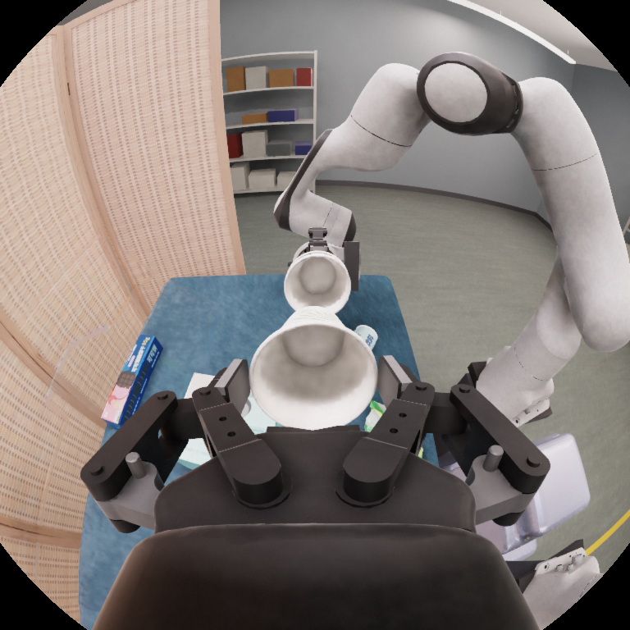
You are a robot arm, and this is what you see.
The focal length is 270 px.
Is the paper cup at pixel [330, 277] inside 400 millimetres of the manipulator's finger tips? yes
